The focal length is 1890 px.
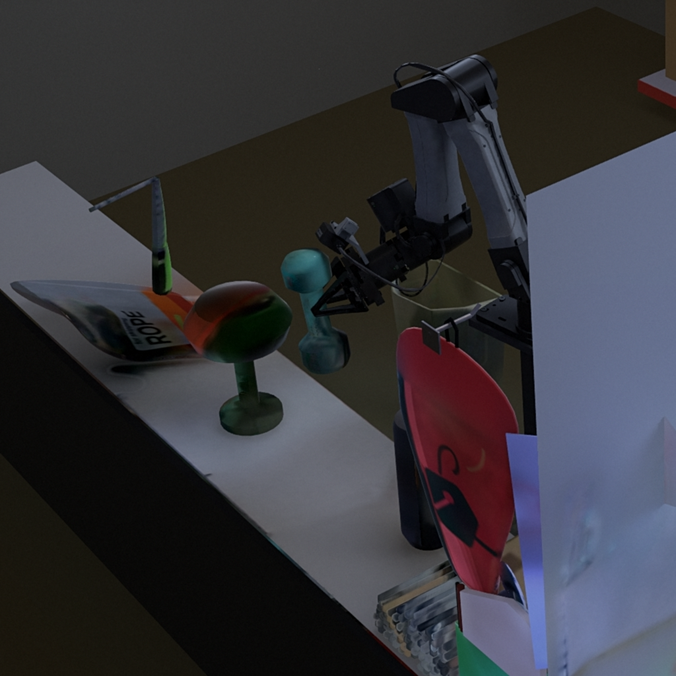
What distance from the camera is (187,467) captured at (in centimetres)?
255.7

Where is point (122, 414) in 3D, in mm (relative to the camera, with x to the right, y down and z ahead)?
(-306, 108, 2677)

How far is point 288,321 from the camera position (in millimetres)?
2530

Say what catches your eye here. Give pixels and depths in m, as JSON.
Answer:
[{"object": "teal dumbbell", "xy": [299, 272], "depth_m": 2.767}, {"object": "red bag", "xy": [441, 396], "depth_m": 1.887}, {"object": "rope pack", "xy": [109, 327], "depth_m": 2.783}]

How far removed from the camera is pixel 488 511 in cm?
189.4

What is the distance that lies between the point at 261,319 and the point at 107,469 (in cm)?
46.2

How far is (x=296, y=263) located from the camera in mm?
2772

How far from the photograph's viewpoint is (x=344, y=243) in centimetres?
278.8

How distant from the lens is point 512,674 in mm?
1971

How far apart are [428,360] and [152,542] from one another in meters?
0.997

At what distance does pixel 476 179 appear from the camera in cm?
262.6

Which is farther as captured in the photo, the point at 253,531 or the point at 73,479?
the point at 73,479

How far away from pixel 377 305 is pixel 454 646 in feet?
2.594

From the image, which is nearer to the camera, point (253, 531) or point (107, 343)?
point (253, 531)

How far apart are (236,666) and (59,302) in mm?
609

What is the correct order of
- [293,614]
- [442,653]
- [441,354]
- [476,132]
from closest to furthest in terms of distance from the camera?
1. [441,354]
2. [442,653]
3. [293,614]
4. [476,132]

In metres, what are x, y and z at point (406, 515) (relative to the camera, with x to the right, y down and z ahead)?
(0.085, 0.220, 2.336)

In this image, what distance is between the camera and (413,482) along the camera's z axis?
7.537 feet
